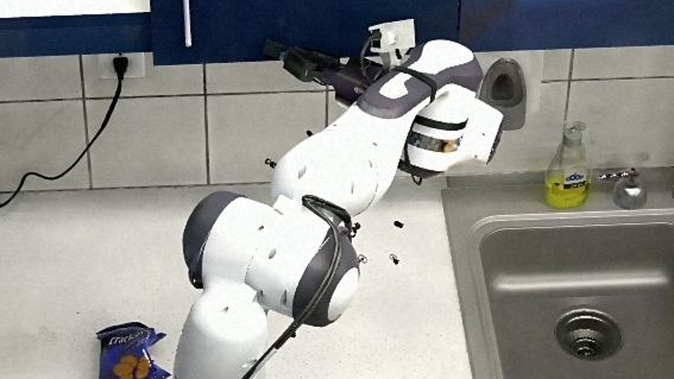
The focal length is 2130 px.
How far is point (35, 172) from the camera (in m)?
3.550
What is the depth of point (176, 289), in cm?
346.4
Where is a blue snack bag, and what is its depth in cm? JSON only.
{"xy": [115, 352], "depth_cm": 328.1}
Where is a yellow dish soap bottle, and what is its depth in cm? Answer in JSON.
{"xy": [571, 170], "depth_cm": 353.2}
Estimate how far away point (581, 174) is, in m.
3.541
